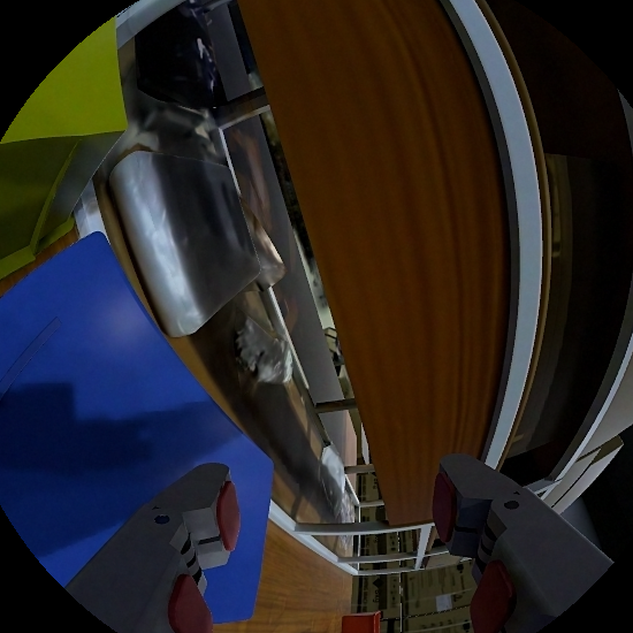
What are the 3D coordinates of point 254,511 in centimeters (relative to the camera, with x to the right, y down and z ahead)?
(-6.1, 18.5, 19.1)

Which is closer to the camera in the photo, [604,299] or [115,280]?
[115,280]

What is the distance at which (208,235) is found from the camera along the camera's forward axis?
1.103ft

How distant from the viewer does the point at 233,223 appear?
0.414 metres

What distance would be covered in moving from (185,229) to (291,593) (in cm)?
78.3

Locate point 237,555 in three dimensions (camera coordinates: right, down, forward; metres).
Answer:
(-0.069, 0.199, 0.143)

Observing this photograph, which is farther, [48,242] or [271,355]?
[271,355]

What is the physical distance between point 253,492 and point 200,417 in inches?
3.96

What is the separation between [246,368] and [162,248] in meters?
0.322

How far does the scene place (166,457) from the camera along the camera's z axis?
0.126m

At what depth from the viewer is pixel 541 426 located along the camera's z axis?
0.316 metres

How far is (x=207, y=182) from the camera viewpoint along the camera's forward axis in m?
0.344

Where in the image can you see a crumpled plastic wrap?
(260, 364)

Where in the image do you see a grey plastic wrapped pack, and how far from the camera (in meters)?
(212, 242), 0.343 meters

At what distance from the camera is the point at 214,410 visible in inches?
7.45

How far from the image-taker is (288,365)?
0.676 m

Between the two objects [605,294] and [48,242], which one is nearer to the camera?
[48,242]

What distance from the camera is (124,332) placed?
0.123 meters

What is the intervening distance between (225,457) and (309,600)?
2.336 feet
